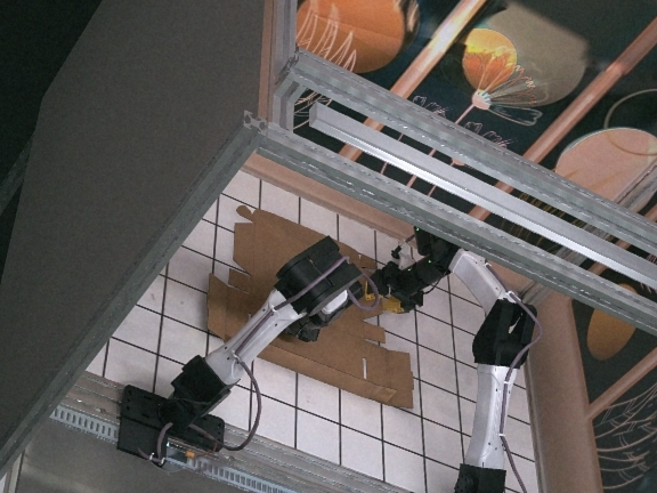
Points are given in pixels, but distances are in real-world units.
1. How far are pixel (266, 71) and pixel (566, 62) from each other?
Roughly 1.37 m.
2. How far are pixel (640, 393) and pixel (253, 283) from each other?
Roughly 0.83 m.
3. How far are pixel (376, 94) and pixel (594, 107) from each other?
Roughly 1.44 m.
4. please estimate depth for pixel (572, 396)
That's 3.23 m.
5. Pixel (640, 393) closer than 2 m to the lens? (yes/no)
No.
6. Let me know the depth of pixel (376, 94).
1.78 m.
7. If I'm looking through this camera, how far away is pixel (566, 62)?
Around 3.04 m.
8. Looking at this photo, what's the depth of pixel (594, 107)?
Depth: 3.13 m.
